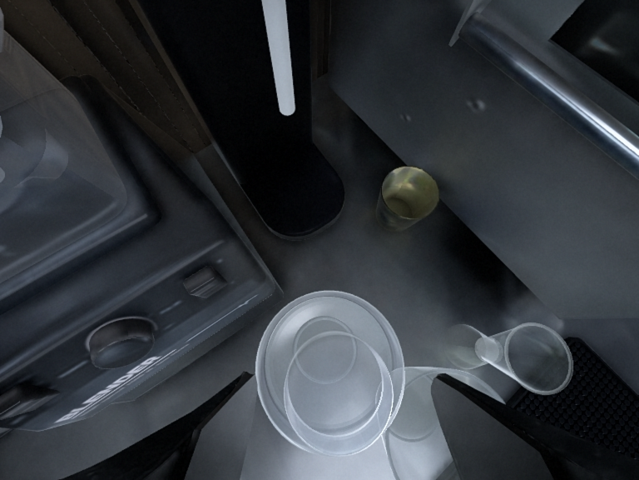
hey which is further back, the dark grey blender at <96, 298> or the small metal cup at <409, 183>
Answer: The small metal cup.
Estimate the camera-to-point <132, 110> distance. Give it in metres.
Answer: 0.230 m.
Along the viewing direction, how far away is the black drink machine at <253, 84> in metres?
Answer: 0.212 m.
